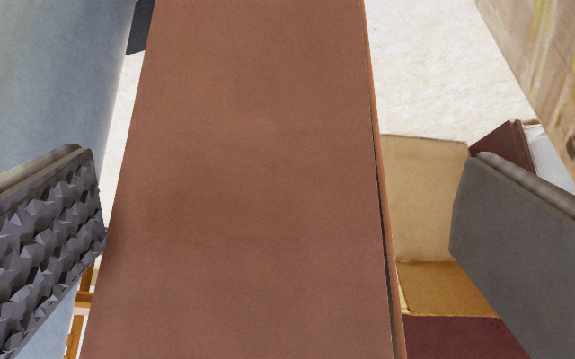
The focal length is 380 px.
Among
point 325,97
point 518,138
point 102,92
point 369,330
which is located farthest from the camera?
point 518,138

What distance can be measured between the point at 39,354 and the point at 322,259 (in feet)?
1.307

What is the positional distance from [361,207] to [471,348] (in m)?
1.375

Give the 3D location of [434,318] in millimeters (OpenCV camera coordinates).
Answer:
(550, 520, 1430)

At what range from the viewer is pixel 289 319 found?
95 mm

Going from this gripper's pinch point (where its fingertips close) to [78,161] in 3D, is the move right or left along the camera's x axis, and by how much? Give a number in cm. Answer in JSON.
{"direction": "left", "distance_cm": 4.2}

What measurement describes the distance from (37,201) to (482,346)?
4.593 ft

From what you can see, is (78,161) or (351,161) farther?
(351,161)

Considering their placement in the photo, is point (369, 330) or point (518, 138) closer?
point (369, 330)

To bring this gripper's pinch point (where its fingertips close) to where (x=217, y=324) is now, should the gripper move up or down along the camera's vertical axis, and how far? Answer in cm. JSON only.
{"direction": "down", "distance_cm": 3.1}

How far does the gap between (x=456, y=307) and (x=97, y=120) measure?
0.940 m

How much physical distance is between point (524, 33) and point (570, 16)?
0.464ft

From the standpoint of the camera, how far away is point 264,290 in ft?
0.320

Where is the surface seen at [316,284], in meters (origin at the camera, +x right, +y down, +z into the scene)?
(0.008, 0.027, 0.099)

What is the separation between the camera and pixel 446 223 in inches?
45.36

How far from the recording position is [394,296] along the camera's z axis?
10.1 cm

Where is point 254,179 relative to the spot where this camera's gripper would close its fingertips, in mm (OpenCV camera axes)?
(-8, -5, 20)

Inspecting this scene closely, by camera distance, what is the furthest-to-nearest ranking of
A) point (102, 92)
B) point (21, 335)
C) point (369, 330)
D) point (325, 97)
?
1. point (102, 92)
2. point (325, 97)
3. point (369, 330)
4. point (21, 335)

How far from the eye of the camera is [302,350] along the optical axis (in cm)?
9.2

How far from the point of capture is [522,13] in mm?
565

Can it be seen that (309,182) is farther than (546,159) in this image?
No

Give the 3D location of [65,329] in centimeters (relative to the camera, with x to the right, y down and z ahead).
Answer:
(-24.1, 16.3, 41.4)

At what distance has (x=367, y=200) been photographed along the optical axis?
0.355ft

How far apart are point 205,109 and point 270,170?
0.095 feet

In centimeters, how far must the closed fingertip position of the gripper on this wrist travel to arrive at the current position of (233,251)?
2.2

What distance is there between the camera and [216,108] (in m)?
0.119

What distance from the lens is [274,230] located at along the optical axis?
0.341 ft
